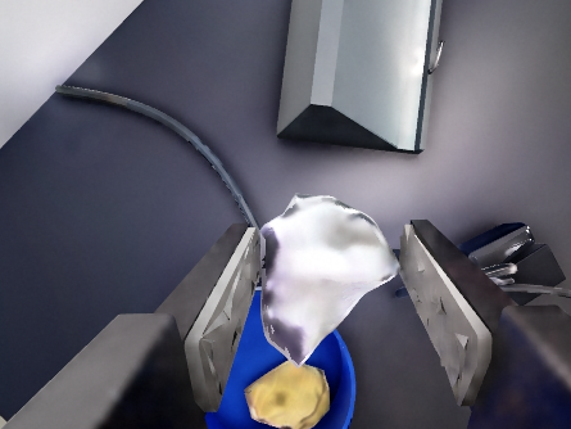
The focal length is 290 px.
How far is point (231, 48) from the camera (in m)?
0.160
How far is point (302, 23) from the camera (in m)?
0.132
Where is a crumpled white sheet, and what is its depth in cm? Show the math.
Pixel: (356, 257)
Opposite edges: (260, 315), (366, 214)
Size in pixels = √((366 − 260)² + (315 − 214)²) = 146 px
Real size ≈ 3.7 cm
Distance from the camera = focal length × real size / size in pixels = 290 × 3.7 / 146 = 7.3 cm
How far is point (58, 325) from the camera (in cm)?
15.9
